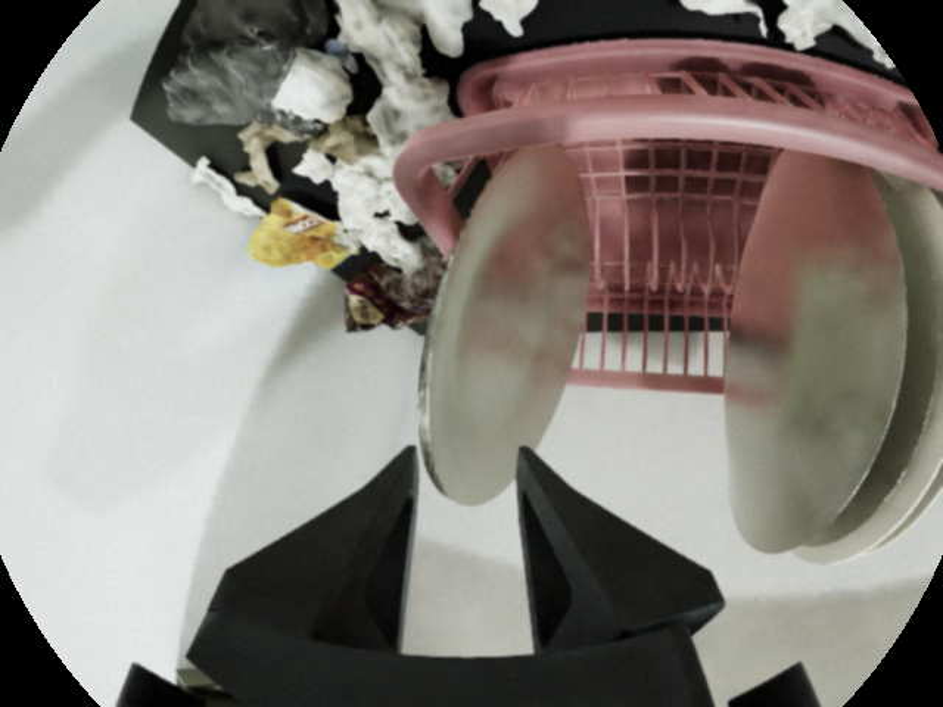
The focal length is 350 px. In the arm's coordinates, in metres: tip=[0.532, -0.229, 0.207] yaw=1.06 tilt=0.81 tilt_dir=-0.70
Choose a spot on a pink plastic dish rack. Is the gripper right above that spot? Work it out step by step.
Pink plastic dish rack: at (640, 111)
Spot straight below the gripper: (524, 165)
Gap right in the picture: about 0.035 m
Gap up in the picture: about 0.062 m
Picture right, in the arm's axes = (cos(yaw), sin(yaw)) = (cos(1.06), sin(1.06)) = (0.489, 0.872)
Picture up, in the arm's axes = (-sin(yaw), cos(yaw)) = (-0.872, 0.489)
Move = gap right * picture right + gap up * picture up = 0.035 * (0.489, 0.872) + 0.062 * (-0.872, 0.489) = (-0.037, 0.061) m
Target = tip + move = (0.532, -0.229) + (-0.037, 0.061) = (0.495, -0.168) m
Distance to move = sqrt((-0.037)^2 + 0.061^2) = 0.071 m
Lined up (within 0.02 m)? 0.071 >= 0.02, so no
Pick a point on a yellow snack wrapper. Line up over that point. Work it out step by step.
Yellow snack wrapper: at (327, 249)
Spot straight below the gripper: (524, 165)
Gap right in the picture: about -0.193 m
Gap up in the picture: about -0.179 m
Picture right, in the arm's axes = (cos(yaw), sin(yaw)) = (cos(1.06), sin(1.06)) = (0.489, 0.872)
Picture up, in the arm's axes = (-sin(yaw), cos(yaw)) = (-0.872, 0.489)
Move = gap right * picture right + gap up * picture up = -0.193 * (0.489, 0.872) + (-0.179) * (-0.872, 0.489) = (0.062, -0.256) m
Target = tip + move = (0.532, -0.229) + (0.062, -0.256) = (0.594, -0.485) m
Distance to move = sqrt(0.062^2 + (-0.256)^2) = 0.263 m
Lined up to begin with (within 0.02 m)? 0.263 >= 0.02, so no
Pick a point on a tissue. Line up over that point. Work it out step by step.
Tissue: at (380, 236)
Spot straight below the gripper: (524, 165)
Gap right in the picture: about -0.134 m
Gap up in the picture: about -0.169 m
Picture right, in the arm's axes = (cos(yaw), sin(yaw)) = (cos(1.06), sin(1.06)) = (0.489, 0.872)
Picture up, in the arm's axes = (-sin(yaw), cos(yaw)) = (-0.872, 0.489)
Move = gap right * picture right + gap up * picture up = -0.134 * (0.489, 0.872) + (-0.169) * (-0.872, 0.489) = (0.082, -0.199) m
Target = tip + move = (0.532, -0.229) + (0.082, -0.199) = (0.614, -0.428) m
Distance to move = sqrt(0.082^2 + (-0.199)^2) = 0.215 m
Lined up to begin with (within 0.02 m)? 0.215 >= 0.02, so no
